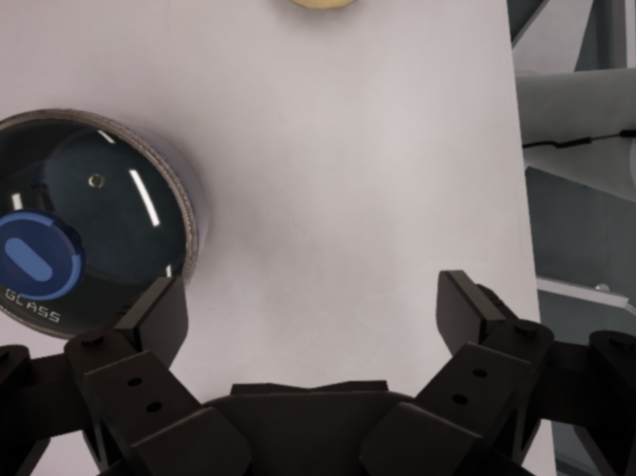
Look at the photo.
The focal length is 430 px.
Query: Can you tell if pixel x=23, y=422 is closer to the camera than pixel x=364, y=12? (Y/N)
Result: Y
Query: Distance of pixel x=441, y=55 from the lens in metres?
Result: 0.362 m
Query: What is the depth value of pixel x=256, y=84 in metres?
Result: 0.365 m
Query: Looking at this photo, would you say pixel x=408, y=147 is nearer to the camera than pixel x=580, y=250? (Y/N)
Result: Y
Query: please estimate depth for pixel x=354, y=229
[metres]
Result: 0.405 m
